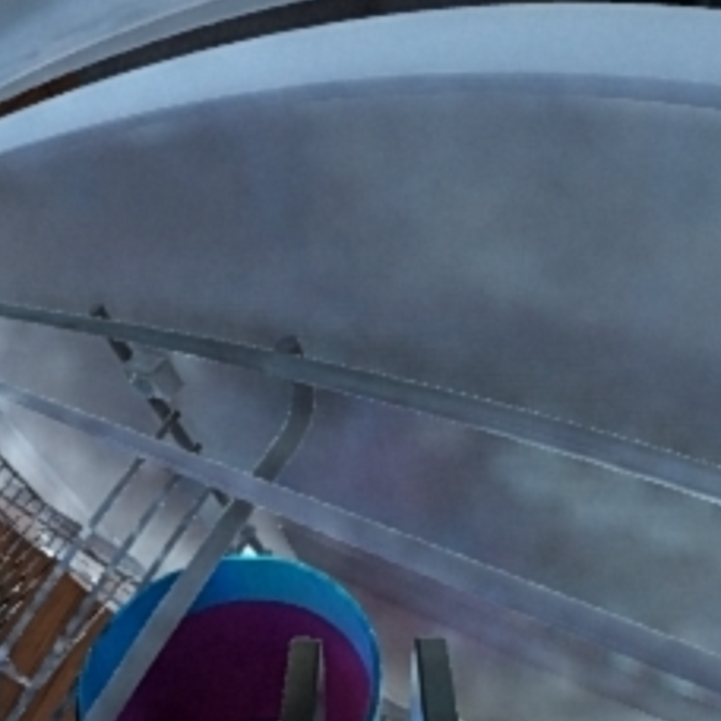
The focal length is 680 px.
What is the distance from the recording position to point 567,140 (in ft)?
0.217

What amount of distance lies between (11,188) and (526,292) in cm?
12.1

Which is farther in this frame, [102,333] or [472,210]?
[102,333]

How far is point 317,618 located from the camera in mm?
181

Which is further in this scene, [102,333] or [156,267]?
[102,333]

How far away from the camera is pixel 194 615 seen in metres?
0.185

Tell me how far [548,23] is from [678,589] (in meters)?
0.091

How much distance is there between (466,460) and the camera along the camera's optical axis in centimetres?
11.7

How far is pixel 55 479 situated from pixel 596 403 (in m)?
0.397

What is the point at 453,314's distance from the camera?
0.094 m

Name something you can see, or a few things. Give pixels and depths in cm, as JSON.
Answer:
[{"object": "white door", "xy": [561, 368], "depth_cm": 8.9}]

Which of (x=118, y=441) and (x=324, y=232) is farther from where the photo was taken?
(x=118, y=441)

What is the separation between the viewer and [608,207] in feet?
0.224

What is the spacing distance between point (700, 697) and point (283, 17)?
1296mm

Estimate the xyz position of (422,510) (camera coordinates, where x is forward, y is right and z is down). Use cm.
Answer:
(14.0, 1.3, 3.1)

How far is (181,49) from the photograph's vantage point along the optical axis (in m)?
1.023

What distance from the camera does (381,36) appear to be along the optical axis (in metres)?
0.093

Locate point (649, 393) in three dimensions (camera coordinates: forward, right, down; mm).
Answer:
(82, 37, 3)
